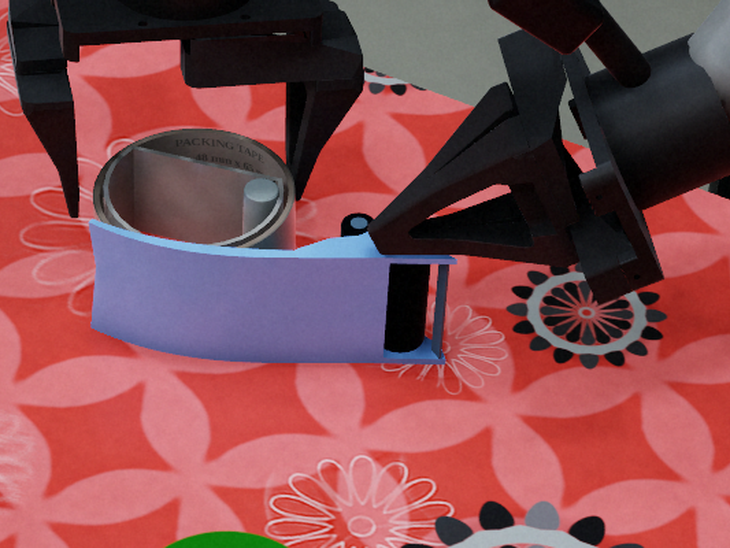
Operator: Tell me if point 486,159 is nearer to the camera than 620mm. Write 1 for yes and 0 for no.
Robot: 0
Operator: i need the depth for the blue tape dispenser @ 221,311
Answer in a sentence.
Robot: From the lens, the blue tape dispenser @ 221,311 is about 1159mm away.
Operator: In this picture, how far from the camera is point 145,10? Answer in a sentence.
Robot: Looking through the camera, point 145,10 is about 1124mm away.
